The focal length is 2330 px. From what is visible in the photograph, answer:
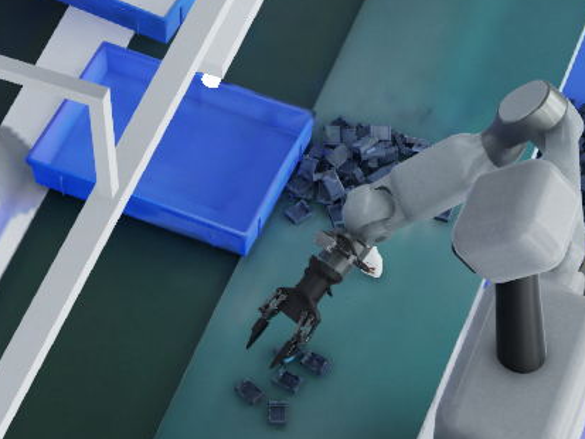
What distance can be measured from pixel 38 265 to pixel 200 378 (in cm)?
39.1

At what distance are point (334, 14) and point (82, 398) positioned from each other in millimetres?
997

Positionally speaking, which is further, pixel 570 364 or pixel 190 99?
pixel 190 99

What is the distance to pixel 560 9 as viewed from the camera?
15.096 feet

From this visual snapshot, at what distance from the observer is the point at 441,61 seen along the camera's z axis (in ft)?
14.831

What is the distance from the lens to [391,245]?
13.979ft

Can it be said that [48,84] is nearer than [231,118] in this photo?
Yes

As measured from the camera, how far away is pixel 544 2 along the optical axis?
461.2 centimetres

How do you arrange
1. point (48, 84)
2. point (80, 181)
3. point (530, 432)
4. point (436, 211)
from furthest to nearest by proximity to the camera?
point (80, 181), point (436, 211), point (530, 432), point (48, 84)

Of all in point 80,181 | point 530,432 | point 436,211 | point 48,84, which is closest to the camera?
point 48,84

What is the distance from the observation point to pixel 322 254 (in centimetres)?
398.6

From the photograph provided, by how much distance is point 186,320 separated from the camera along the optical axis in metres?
4.176

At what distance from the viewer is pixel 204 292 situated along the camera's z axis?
4212 mm

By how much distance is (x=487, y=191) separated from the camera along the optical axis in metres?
3.229

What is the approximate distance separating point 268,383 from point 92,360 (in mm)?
316

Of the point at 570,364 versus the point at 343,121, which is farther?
the point at 343,121

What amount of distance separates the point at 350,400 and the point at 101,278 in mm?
520

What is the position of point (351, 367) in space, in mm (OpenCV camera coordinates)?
(105, 260, 4105)

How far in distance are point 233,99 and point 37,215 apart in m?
0.432

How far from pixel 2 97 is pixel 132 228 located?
400 millimetres

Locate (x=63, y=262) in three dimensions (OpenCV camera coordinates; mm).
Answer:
(-290, 55, 2949)

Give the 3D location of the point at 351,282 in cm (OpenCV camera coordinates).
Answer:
(10.7, 11.4, 421.2)

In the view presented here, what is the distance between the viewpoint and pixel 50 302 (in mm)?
2913
